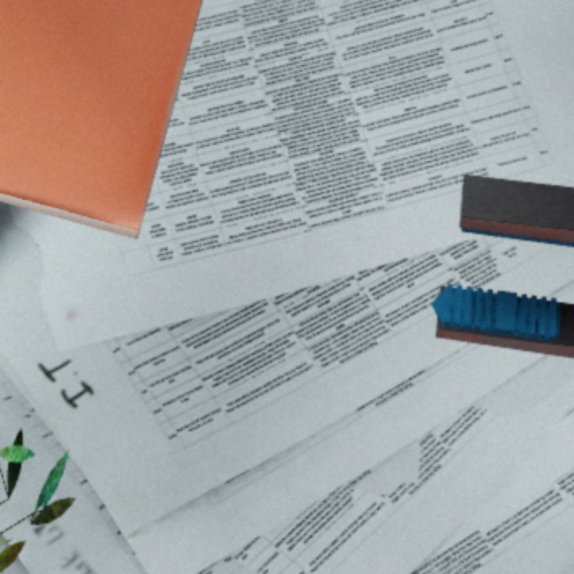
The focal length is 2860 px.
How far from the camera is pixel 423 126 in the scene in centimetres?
152.4

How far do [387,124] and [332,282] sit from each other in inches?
4.02

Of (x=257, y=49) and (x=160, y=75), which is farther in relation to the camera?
(x=257, y=49)

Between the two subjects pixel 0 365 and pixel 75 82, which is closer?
pixel 75 82

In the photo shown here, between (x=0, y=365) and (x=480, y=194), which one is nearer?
(x=480, y=194)

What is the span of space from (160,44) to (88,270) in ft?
1.139

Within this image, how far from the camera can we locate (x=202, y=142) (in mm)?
1531

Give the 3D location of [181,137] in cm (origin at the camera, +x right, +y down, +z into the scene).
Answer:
(-5.7, -8.0, 153.3)

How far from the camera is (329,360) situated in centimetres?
145.3

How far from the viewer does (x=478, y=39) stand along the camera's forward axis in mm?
1550

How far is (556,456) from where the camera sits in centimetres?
141.7

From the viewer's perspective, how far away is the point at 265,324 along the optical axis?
1.467 meters

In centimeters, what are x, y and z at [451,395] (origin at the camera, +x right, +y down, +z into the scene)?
(8.3, 5.5, 143.8)

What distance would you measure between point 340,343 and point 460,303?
1.071 feet

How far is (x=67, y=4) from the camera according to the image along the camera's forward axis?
3.808ft

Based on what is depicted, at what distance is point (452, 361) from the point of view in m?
1.448

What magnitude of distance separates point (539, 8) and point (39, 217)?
0.295 meters

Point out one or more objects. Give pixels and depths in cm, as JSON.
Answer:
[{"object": "white sheet", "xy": [202, 519], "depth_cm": 140.6}, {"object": "orange book", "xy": [51, 86], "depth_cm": 112.9}]
